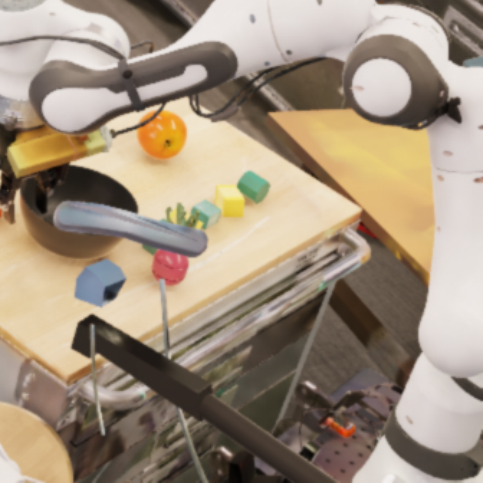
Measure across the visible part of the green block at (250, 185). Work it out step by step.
Physical size: about 4.8 cm
Edge pixels: (240, 179), (266, 195)
Apparent size = sqrt((266 - 240)^2 + (195 - 179)^2) = 31 px
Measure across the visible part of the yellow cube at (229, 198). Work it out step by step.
Physical size: about 4.8 cm
Edge pixels: (229, 185), (229, 217)
Apparent size = 217 - 185 = 32 px
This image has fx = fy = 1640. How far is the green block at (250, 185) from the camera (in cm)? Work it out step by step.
Depth = focal length * physical size / apparent size = 1640 * 4.8 / 31 = 253.9 cm
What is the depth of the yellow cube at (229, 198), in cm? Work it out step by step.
Depth = focal length * physical size / apparent size = 1640 * 4.8 / 32 = 246.0 cm
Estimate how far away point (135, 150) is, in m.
2.571
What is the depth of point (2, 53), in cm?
205.3
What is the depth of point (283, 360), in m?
2.639
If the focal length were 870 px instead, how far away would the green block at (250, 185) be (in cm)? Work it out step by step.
Depth = focal length * physical size / apparent size = 870 * 4.8 / 31 = 134.7 cm
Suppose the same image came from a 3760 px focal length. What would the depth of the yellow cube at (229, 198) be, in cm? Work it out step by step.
Depth = focal length * physical size / apparent size = 3760 * 4.8 / 32 = 564.0 cm
